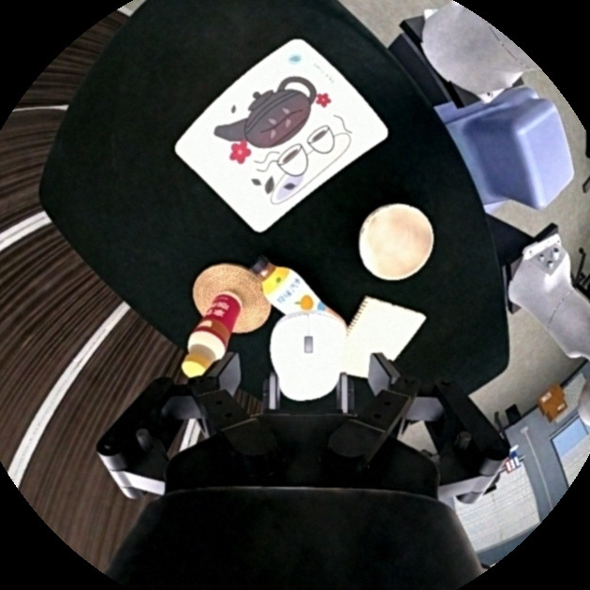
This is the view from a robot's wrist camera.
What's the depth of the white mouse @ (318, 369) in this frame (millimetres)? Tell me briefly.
The z-distance from the camera to the white mouse @ (318, 369) is 177 millimetres.
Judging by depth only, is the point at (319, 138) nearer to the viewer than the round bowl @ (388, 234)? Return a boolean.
true
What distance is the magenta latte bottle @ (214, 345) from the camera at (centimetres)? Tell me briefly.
The depth of the magenta latte bottle @ (214, 345) is 30.5 centimetres.
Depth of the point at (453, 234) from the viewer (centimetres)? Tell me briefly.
The depth of the point at (453, 234) is 34.4 centimetres.
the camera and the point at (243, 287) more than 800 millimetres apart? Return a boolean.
false
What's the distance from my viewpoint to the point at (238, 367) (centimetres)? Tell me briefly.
Relative to the camera, the point at (238, 367) sits at a depth of 14.2 centimetres.
